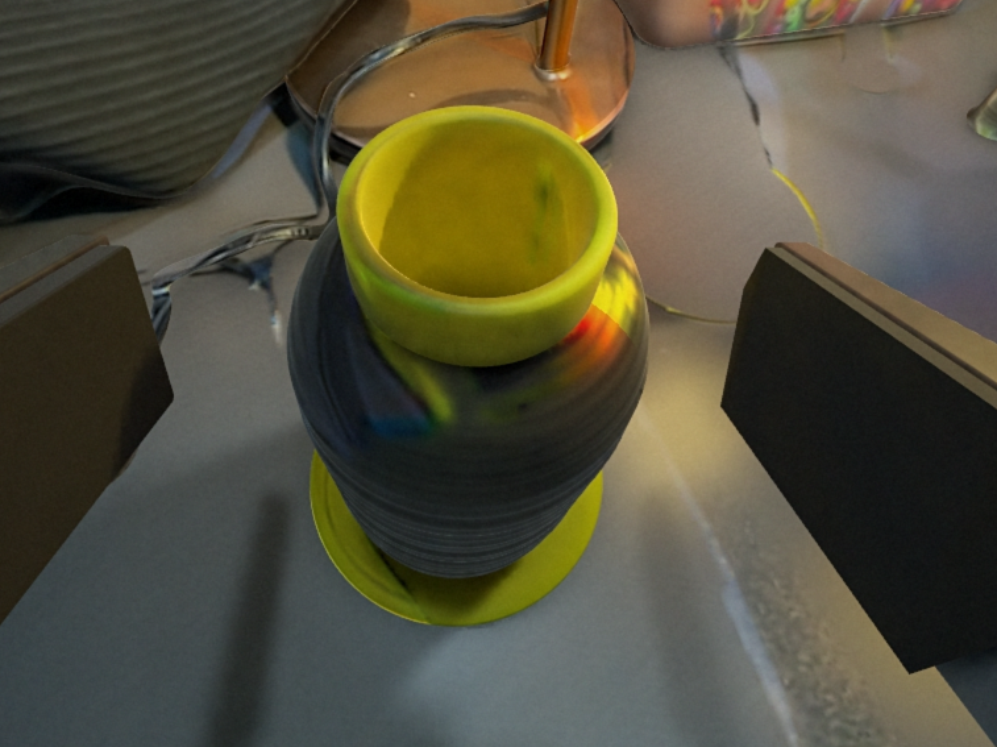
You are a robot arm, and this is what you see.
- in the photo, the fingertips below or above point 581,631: above
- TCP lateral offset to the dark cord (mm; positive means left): 72
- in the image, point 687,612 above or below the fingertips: below
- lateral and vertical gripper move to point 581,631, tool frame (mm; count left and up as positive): [-27, -84]
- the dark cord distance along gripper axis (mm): 84
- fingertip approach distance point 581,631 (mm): 11
